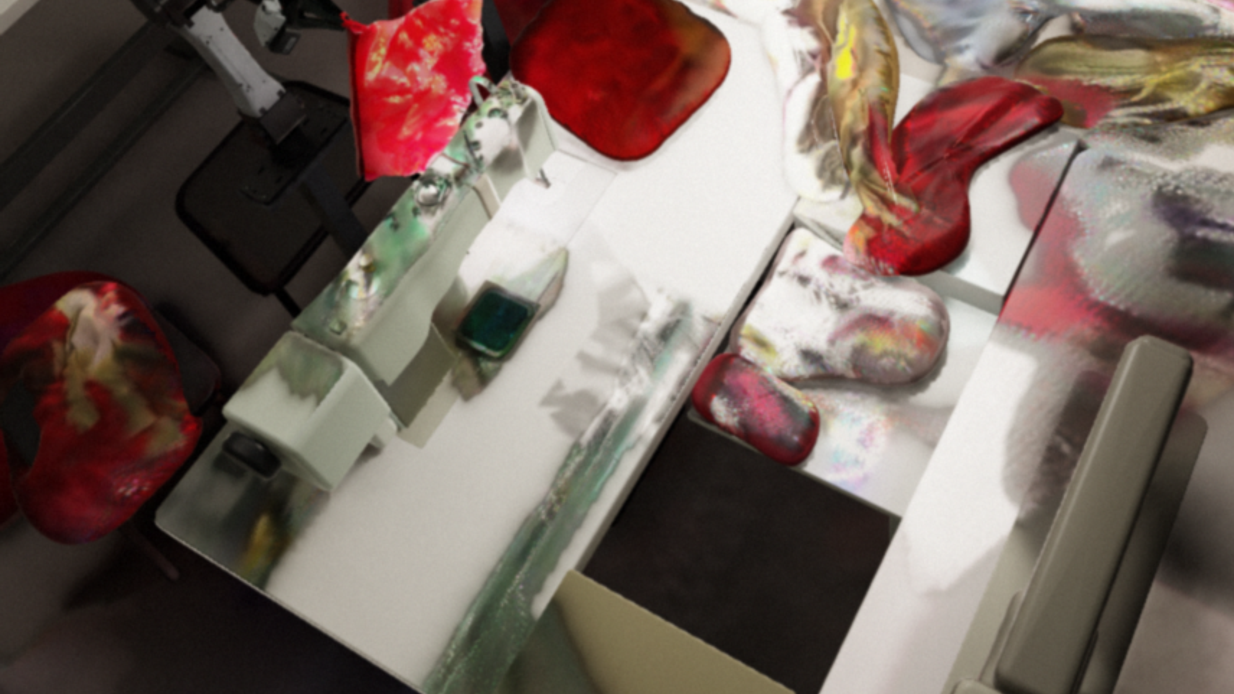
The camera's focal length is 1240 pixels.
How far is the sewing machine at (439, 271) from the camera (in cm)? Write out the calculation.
Physical size ≈ 59.7 cm
Opposite edges: (289, 472), (552, 123)
Apparent size = √((552 - 289)² + (472 - 123)²) = 437 px
Depth = focal length · physical size / apparent size = 1240 · 59.7 / 437 = 169.4 cm
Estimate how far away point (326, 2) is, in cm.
164.3
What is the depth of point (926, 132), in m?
1.91
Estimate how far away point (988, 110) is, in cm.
190.4
